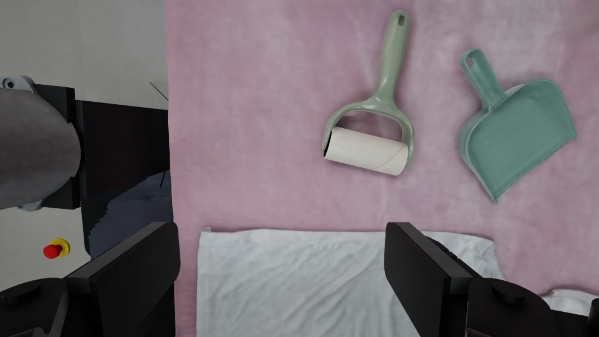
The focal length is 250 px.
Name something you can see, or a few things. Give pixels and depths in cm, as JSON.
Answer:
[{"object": "lint roller", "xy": [386, 105], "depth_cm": 30.5}, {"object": "cream cylindrical roll", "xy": [361, 150], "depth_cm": 31.2}, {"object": "green dustpan", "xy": [519, 128], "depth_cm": 34.7}]

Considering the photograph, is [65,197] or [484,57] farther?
[65,197]

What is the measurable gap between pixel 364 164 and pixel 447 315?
0.272m

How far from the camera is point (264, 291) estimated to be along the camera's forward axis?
392 millimetres

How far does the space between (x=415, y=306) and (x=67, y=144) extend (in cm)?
43.8

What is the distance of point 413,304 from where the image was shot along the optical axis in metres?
0.071

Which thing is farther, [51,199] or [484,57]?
[51,199]

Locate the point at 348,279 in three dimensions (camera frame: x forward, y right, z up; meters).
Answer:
(0.383, 0.075, -0.169)

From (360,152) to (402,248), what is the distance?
24.2 centimetres

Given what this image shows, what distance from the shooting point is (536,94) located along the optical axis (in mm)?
338

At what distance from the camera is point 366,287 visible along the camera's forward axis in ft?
1.277

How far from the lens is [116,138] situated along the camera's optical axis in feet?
1.381

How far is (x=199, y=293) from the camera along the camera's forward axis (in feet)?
1.277

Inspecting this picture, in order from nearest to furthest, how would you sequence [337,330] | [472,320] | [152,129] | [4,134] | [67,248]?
[472,320] < [4,134] < [337,330] < [152,129] < [67,248]

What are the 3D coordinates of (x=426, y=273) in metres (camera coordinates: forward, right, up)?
(0.064, 0.032, -0.027)

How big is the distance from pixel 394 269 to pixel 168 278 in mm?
77

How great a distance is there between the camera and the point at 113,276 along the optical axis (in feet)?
0.201

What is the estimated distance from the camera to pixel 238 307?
1.300 ft
